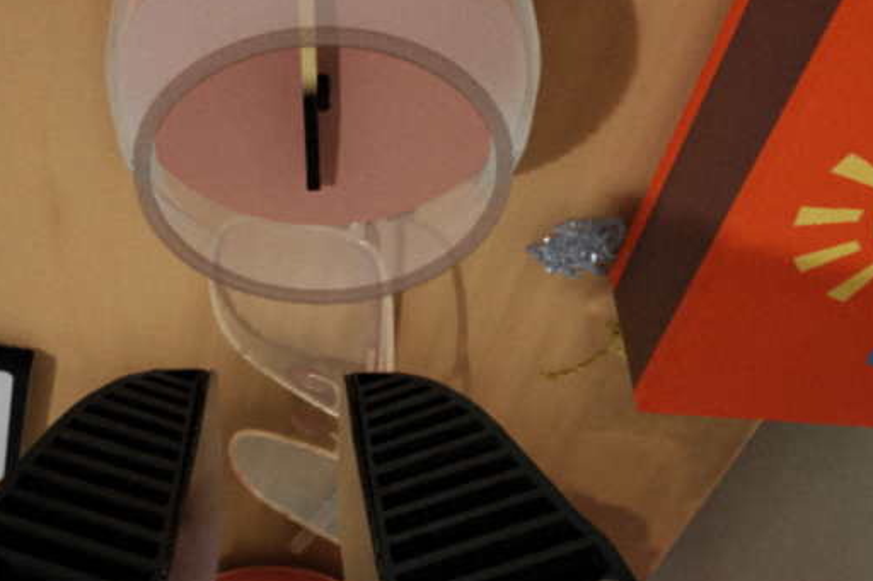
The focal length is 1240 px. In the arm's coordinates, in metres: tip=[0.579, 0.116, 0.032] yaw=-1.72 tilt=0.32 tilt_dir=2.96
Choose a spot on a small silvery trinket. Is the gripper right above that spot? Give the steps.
Small silvery trinket: at (575, 242)
Going straight down, the gripper lands at: (287, 74)
Gap right in the image ≈ 0.062 m
Gap up in the image ≈ -0.072 m
Image right, in the arm's axes = (cos(yaw), sin(yaw)) = (cos(-1.72), sin(-1.72)) = (-0.149, -0.989)
Image up, in the arm's axes = (-sin(yaw), cos(yaw)) = (0.989, -0.149)
Move = gap right * image right + gap up * image up = 0.062 * (-0.149, -0.989) + (-0.072) * (0.989, -0.149) = (-0.080, -0.051) m
New position = tip + move = (0.579, 0.116) + (-0.080, -0.051) = (0.499, 0.065) m
Length of the move = sqrt((-0.080)^2 + (-0.051)^2) = 0.095 m
Lined up (within 0.02 m)? 0.095 >= 0.02, so no
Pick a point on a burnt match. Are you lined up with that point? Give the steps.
Burnt match: at (312, 128)
Going straight down, the gripper lands at: (287, 74)
Gap right in the image ≈ 0.004 m
Gap up in the image ≈ -0.006 m
Image right, in the arm's axes = (cos(yaw), sin(yaw)) = (cos(-1.72), sin(-1.72)) = (-0.149, -0.989)
Image up, in the arm's axes = (-sin(yaw), cos(yaw)) = (0.989, -0.149)
Move = gap right * image right + gap up * image up = 0.004 * (-0.149, -0.989) + (-0.006) * (0.989, -0.149) = (-0.007, -0.003) m
New position = tip + move = (0.579, 0.116) + (-0.007, -0.003) = (0.572, 0.113) m
Length of the move = sqrt((-0.007)^2 + (-0.003)^2) = 0.008 m
Lined up (within 0.02 m)? 0.008 < 0.02, so yes
